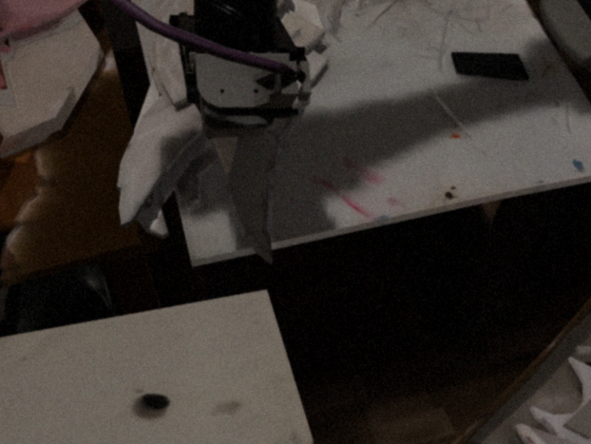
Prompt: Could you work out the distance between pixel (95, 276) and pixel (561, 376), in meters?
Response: The straight-line distance between pixel (95, 276) and pixel (561, 376) is 0.618 m.

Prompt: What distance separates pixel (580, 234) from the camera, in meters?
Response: Along the camera's viewing axis, pixel (580, 234) is 1.107 m out.

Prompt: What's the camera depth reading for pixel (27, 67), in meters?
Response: From the viewpoint of this photo, pixel (27, 67) is 0.814 m away.

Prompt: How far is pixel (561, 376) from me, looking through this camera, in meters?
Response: Pixel (561, 376) sits 1.006 m from the camera.

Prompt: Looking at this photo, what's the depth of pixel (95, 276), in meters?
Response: The photo places pixel (95, 276) at a depth of 0.725 m.

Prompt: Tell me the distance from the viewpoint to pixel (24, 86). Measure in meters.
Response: From the viewpoint of this photo, pixel (24, 86) is 0.800 m away.

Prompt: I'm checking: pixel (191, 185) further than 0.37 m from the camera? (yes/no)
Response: yes

